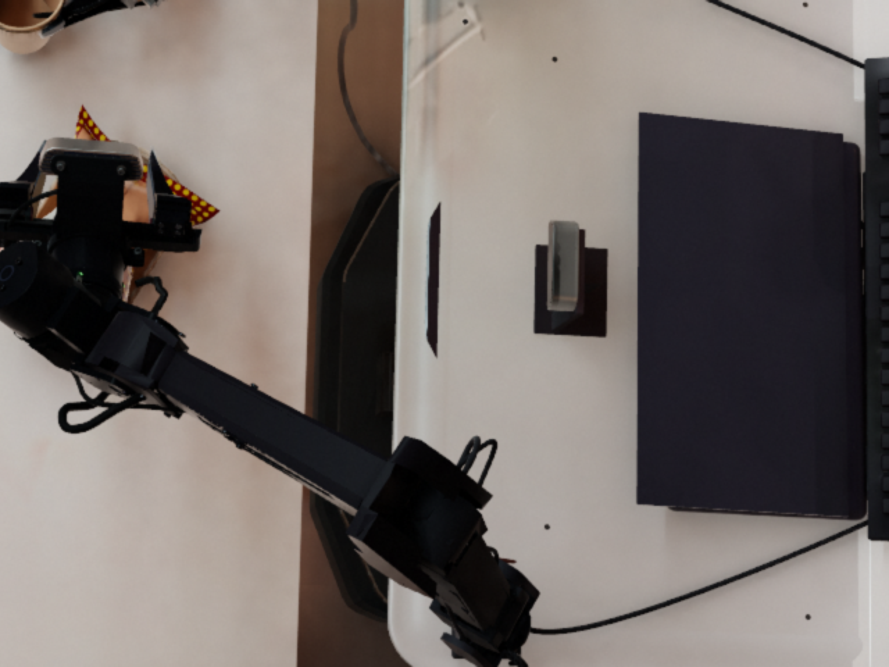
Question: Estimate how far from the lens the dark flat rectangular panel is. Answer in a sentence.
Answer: It's roughly 201 centimetres from the lens.

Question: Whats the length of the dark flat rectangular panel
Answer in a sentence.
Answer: It measures roughly 36 centimetres.

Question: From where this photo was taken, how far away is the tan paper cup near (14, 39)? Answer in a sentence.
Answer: The tan paper cup near (14, 39) sits about 194 centimetres away.

